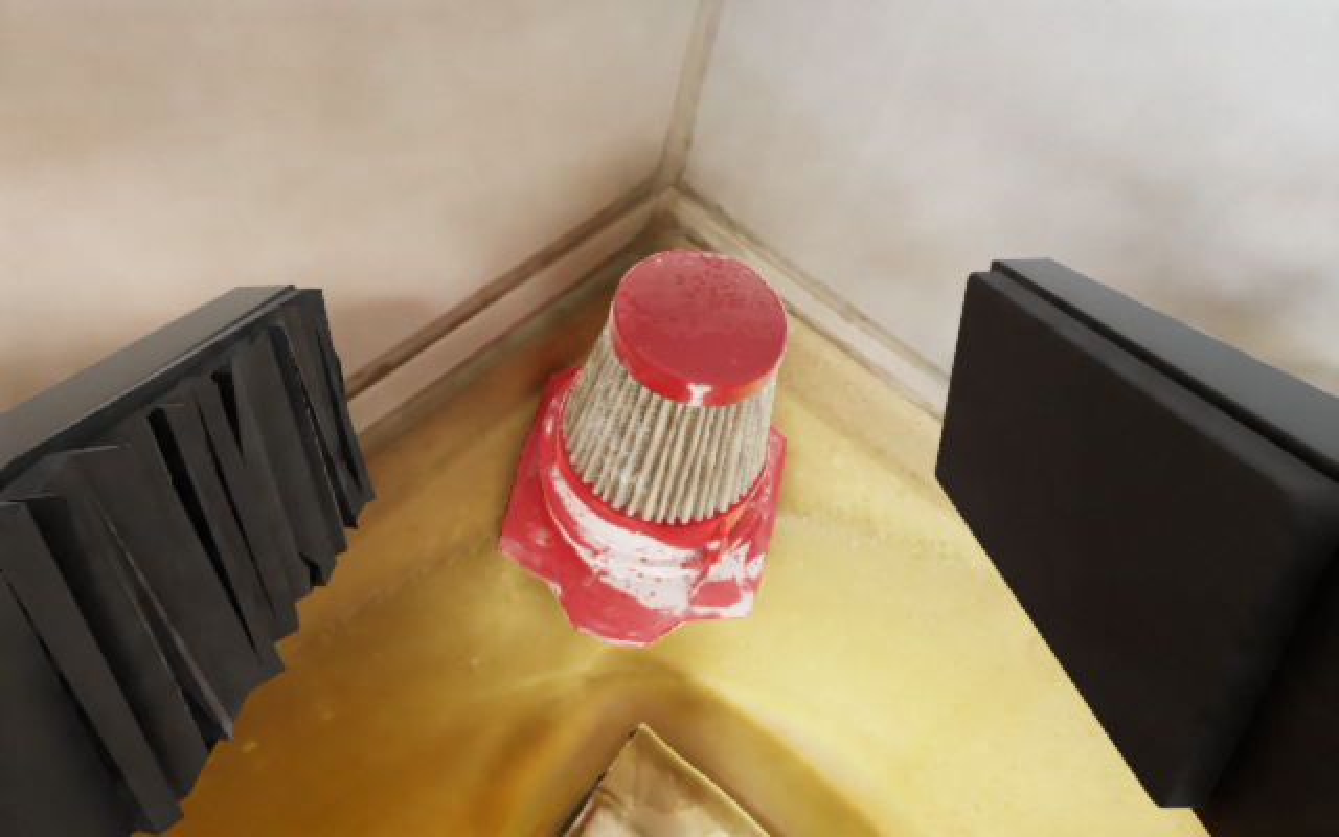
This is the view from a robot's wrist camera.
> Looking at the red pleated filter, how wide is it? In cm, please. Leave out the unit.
9.8
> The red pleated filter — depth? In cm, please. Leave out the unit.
21.9
